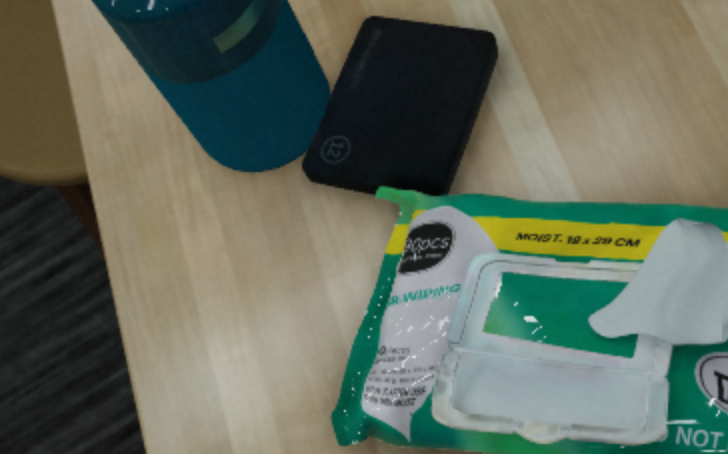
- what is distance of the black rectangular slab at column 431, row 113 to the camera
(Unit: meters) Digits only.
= 0.697
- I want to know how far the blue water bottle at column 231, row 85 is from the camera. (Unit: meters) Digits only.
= 0.637
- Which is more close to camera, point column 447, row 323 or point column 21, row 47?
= point column 447, row 323
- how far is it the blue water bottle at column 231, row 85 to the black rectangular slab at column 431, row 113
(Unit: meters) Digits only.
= 0.130
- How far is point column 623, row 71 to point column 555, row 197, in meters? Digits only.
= 0.094
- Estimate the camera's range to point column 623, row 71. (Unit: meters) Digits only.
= 0.701
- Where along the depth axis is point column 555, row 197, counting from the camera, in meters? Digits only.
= 0.676
